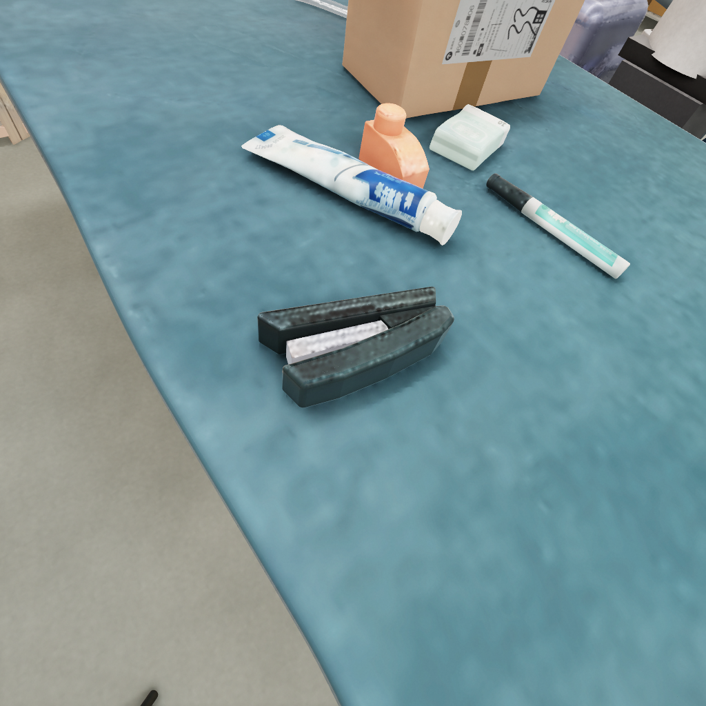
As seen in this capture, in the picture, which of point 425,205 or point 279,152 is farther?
point 279,152

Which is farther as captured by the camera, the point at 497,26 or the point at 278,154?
the point at 497,26

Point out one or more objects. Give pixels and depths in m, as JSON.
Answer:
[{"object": "black stapler", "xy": [318, 369], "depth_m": 0.239}]

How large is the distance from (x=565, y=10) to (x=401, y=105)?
0.689ft

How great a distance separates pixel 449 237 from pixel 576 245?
0.116m

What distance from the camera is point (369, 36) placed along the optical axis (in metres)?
0.448

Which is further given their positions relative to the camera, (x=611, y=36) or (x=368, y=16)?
(x=611, y=36)

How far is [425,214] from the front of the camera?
1.107 ft

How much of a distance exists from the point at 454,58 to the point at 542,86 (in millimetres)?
171

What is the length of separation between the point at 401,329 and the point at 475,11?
351 millimetres

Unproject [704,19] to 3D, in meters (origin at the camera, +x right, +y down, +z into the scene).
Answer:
(0.485, -0.461, 0.591)

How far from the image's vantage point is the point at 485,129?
0.432 metres

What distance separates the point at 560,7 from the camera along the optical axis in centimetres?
45.5

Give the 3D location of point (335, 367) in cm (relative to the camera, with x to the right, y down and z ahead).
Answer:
(-1.0, 0.8, 24.1)

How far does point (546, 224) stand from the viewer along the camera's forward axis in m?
0.383

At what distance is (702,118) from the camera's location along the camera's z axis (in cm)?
67.4

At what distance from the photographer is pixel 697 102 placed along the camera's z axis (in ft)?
2.056

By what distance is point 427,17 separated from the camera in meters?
0.388
